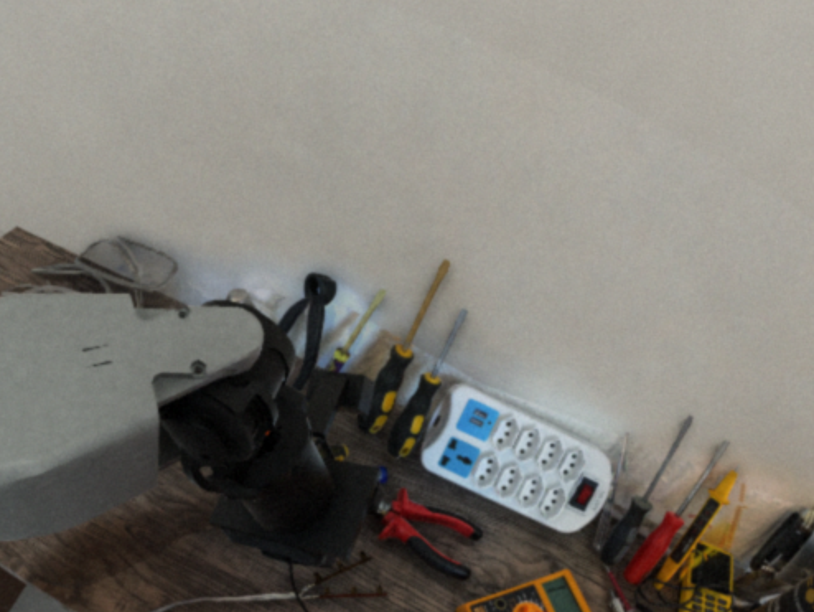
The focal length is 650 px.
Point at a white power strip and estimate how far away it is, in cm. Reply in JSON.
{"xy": [473, 447], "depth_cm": 64.4}
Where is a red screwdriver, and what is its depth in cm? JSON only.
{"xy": [631, 574], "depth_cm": 63.8}
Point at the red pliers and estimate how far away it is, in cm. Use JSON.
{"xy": [444, 563], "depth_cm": 58.7}
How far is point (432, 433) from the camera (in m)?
0.656
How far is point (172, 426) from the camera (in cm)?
29.3
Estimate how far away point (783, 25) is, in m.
0.329
